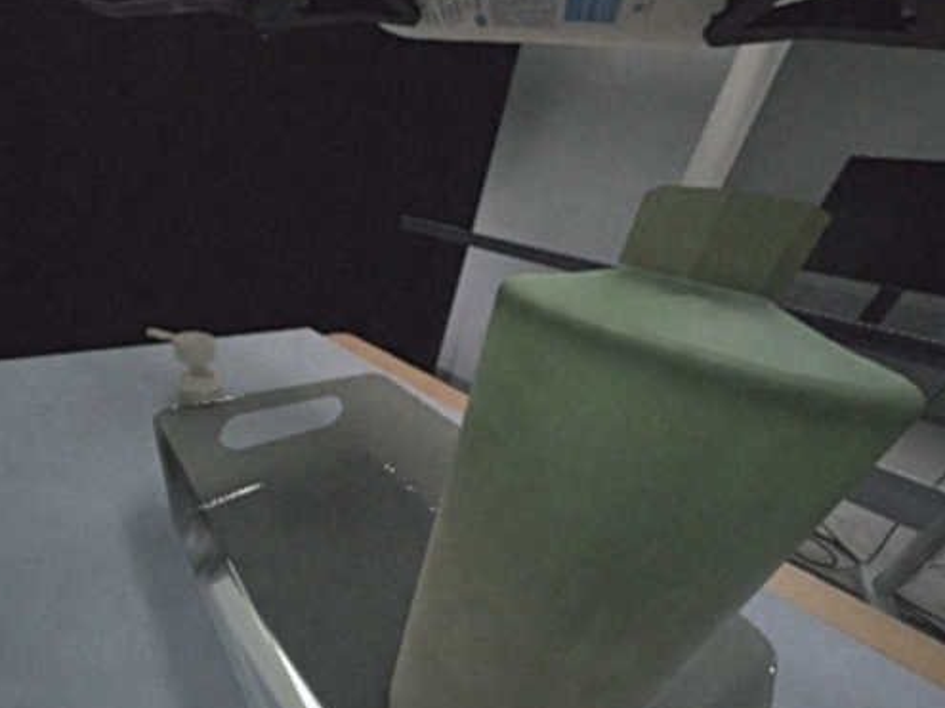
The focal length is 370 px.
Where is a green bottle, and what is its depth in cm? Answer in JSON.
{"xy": [629, 445], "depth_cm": 5.8}
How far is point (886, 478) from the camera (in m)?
1.07
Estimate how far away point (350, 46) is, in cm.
114.9
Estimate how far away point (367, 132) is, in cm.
128.4
